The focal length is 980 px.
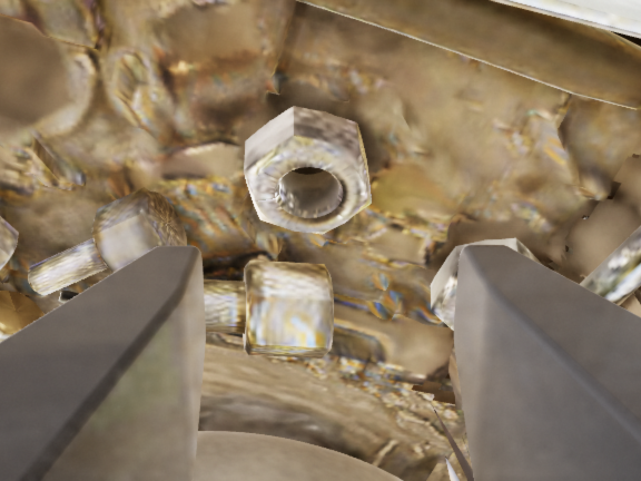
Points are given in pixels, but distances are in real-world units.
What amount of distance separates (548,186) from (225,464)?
0.186ft

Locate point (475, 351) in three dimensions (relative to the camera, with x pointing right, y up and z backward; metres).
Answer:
(0.013, -0.009, -0.082)

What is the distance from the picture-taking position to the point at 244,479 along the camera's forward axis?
0.13 metres

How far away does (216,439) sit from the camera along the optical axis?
0.14 m

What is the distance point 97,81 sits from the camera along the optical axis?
118mm

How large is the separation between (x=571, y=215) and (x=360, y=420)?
50mm

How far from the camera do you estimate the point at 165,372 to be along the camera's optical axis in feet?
0.23

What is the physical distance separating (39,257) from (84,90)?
2.9cm

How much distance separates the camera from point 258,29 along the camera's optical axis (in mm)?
112

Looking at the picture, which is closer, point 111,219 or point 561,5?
point 561,5

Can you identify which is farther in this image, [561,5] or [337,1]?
[337,1]

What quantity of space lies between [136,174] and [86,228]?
0.01 metres

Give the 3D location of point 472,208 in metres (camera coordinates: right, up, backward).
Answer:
(0.020, 0.004, -0.132)

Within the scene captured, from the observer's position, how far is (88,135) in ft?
0.40

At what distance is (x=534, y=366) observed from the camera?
6.8 cm

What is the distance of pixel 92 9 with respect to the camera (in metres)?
0.11

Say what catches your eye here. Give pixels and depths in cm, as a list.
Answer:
- steel nut (264, 176): 11.4 cm
- metal bolt (116, 236): 12.1 cm

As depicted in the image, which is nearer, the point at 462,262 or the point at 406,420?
the point at 462,262
